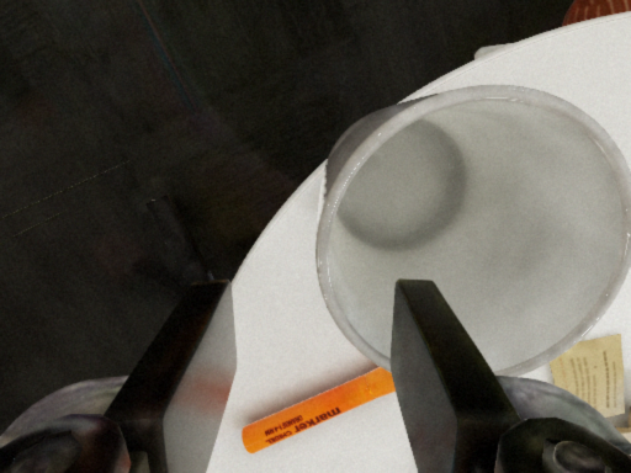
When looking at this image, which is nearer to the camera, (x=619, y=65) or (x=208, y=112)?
(x=619, y=65)

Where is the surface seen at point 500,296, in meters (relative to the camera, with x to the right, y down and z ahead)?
(0.073, 0.023, 0.153)

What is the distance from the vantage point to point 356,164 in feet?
0.335

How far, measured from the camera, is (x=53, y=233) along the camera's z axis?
3.319ft

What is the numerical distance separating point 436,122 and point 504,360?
0.393 ft

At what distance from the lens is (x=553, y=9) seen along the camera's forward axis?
86.9cm

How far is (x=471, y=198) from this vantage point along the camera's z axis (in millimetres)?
207

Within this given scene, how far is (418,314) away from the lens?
2.47 inches

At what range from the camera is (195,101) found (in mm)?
920

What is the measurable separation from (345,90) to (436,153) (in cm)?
76.0

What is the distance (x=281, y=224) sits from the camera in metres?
0.235

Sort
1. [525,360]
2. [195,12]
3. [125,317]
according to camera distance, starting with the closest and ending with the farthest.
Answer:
1. [525,360]
2. [195,12]
3. [125,317]

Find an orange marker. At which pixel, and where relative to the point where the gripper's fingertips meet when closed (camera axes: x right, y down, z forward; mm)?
(355, 397), offset (26, 87, 172)

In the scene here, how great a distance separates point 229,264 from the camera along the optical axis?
1.041m

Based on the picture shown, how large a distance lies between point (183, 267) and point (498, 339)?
905mm

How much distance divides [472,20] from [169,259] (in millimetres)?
931

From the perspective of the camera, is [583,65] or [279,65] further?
[279,65]

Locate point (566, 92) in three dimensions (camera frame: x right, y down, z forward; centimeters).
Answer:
(13.7, -7.8, 21.3)
